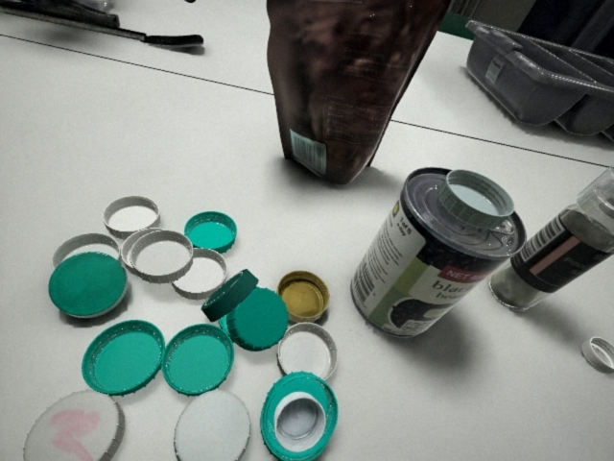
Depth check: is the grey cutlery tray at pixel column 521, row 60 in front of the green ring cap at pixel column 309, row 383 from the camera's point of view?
nope
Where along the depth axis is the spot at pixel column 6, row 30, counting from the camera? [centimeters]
41.4cm
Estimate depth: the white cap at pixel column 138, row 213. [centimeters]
25.9cm
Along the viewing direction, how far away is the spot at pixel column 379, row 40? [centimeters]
25.7cm
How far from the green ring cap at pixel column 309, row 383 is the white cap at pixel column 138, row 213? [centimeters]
19.3cm
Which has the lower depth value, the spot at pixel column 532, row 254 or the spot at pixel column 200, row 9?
the spot at pixel column 532, row 254
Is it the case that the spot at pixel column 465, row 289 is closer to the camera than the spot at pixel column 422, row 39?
yep
